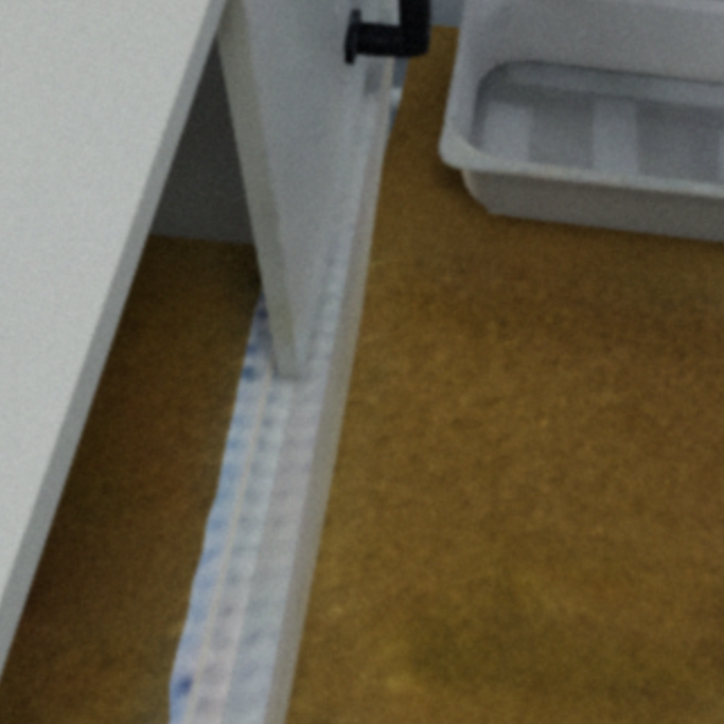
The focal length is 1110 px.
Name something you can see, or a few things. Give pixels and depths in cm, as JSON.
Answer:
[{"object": "white plastic tub", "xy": [542, 113], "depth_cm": 123.7}, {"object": "sliding cabinet door", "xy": [287, 84], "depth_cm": 62.3}]

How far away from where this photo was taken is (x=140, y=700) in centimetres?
68.2

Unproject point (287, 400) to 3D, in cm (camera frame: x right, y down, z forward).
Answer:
(-5.1, 2.6, 78.7)

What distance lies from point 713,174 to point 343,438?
20.02 inches

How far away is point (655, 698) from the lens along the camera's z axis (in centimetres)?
91.4

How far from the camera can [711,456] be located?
1.020 m

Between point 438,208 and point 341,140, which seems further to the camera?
point 438,208

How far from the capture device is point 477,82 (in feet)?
4.117

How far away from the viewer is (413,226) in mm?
1162

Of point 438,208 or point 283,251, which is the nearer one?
point 283,251

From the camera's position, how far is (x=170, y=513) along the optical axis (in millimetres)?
744

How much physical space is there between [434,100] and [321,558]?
0.554m

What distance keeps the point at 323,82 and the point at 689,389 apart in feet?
1.675

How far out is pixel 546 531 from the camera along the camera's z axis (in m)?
0.988

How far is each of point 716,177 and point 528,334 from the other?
299 mm

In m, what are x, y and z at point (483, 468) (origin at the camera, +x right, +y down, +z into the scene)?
(0.111, 0.095, 1.020)

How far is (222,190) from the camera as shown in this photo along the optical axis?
80.7 centimetres
